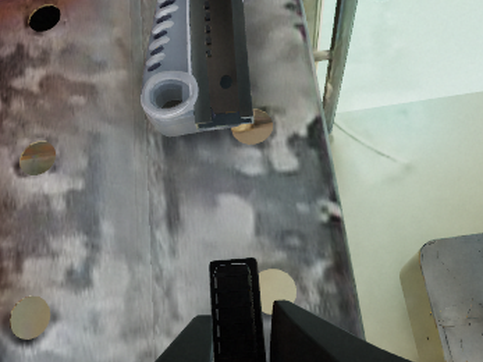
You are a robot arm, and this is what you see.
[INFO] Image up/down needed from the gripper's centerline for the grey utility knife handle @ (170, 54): Up.
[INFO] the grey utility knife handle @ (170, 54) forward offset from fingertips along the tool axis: 7.5 cm.
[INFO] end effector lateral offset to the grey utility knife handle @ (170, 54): 1.7 cm left.
